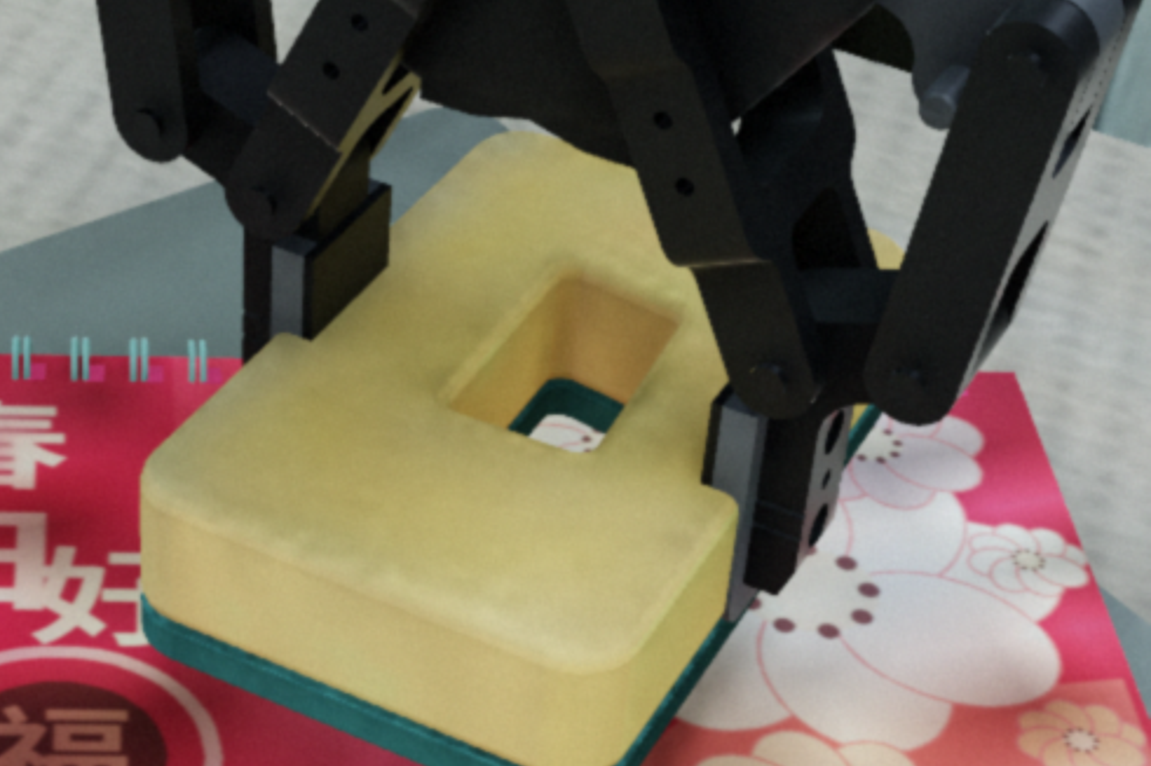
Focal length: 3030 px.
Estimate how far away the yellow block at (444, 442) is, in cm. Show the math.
Physical size ≈ 7.5 cm
Opposite edges: (283, 332), (728, 638)
Apparent size = √((728 − 283)² + (638 − 332)²) = 540 px
Depth = focal length × physical size / apparent size = 3030 × 7.5 / 540 = 42.1 cm
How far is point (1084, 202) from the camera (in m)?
0.653
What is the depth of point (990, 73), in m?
0.345
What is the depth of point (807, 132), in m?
0.383
